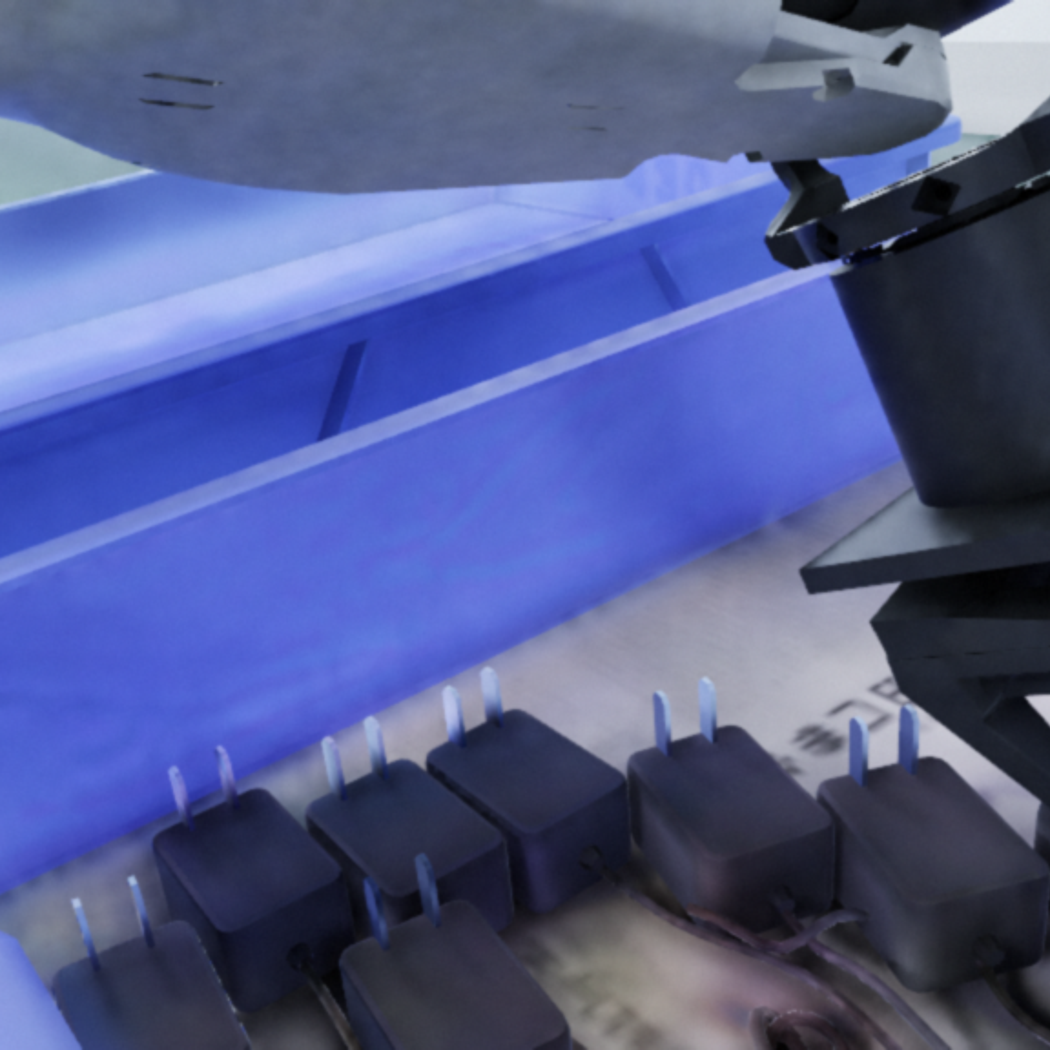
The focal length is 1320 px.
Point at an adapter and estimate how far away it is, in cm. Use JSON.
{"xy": [937, 833], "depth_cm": 29.5}
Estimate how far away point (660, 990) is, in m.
0.300
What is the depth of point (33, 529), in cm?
49.9
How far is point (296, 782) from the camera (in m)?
0.390
